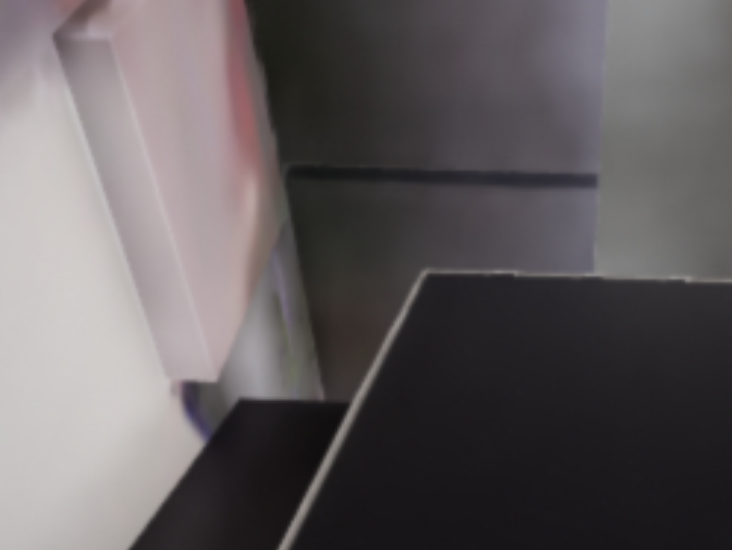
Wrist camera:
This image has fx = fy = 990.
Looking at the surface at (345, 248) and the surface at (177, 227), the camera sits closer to the surface at (177, 227).
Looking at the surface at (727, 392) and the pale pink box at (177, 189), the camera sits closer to the surface at (727, 392).
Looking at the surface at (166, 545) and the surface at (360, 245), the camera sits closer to the surface at (166, 545).
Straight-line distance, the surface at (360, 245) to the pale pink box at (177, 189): 0.115 metres.
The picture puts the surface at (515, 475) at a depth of 0.112 metres.
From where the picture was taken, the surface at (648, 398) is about 0.130 metres away.
